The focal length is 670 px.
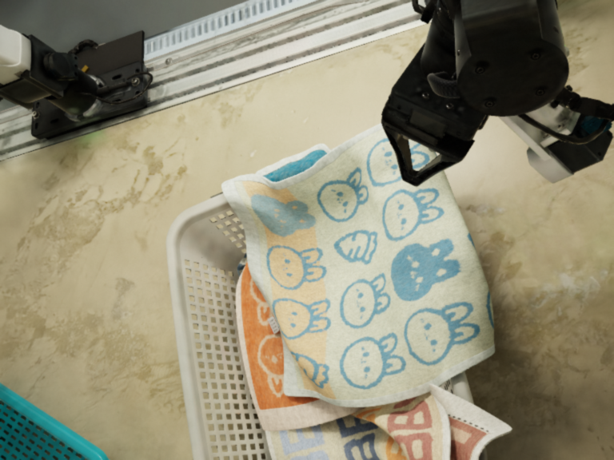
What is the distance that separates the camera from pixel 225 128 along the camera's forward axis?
88.0 cm

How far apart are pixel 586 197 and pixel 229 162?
16.93 inches

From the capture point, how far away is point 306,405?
687 mm

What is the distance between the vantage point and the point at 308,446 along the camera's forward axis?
681 mm

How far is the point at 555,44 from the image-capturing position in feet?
1.100

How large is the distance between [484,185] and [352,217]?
151 mm

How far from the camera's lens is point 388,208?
629 mm

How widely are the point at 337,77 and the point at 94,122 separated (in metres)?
0.385

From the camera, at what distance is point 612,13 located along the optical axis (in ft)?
2.373

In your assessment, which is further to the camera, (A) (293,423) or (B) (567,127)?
(A) (293,423)

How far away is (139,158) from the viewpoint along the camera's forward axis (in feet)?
3.027

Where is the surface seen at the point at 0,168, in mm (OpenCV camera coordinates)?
(-473, -94, 1027)

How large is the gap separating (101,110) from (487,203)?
566 millimetres

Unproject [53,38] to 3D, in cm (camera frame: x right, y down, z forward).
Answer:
(-41.1, -31.0, 107.7)

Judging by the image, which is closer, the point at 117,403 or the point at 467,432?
the point at 467,432

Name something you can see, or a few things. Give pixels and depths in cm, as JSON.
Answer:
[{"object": "white plastic basket", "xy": [182, 245], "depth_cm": 72.8}, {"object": "rabbit pattern towel", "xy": [343, 311], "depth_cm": 66.0}, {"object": "teal plastic basket", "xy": [13, 402], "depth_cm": 73.3}, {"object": "orange towel", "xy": [261, 357], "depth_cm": 71.3}]

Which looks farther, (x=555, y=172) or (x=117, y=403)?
(x=117, y=403)

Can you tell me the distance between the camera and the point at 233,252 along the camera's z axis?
0.780 meters
